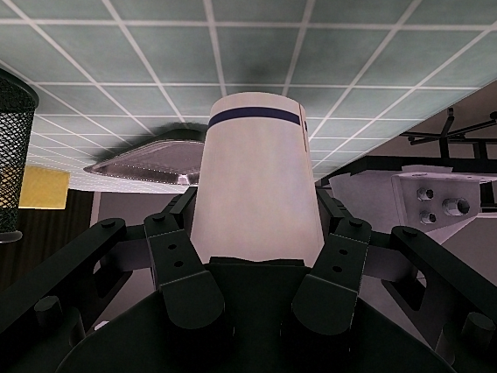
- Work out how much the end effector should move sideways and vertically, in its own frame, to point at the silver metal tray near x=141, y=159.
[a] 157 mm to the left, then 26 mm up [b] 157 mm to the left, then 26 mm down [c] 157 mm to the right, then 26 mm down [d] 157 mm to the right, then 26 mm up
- [b] 157 mm to the left, then 26 mm down
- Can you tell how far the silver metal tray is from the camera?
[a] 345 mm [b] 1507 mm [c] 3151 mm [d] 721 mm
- [a] 345 mm
